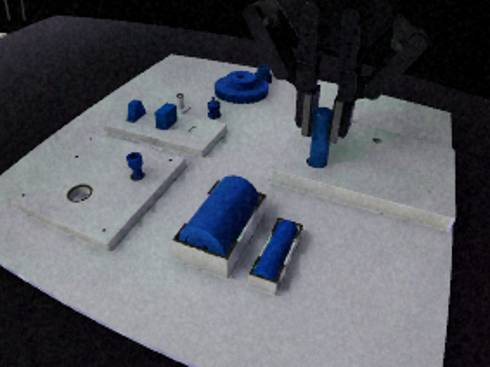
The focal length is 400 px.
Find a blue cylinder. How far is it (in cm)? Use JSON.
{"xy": [319, 149], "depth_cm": 31.4}
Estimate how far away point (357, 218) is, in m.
0.30
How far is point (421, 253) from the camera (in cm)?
27.1
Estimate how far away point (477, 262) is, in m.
0.27
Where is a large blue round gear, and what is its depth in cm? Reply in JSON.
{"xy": [238, 89], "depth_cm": 43.5}
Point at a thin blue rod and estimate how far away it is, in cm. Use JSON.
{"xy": [269, 269], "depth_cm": 24.0}
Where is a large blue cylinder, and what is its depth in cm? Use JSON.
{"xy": [227, 217], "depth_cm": 25.2}
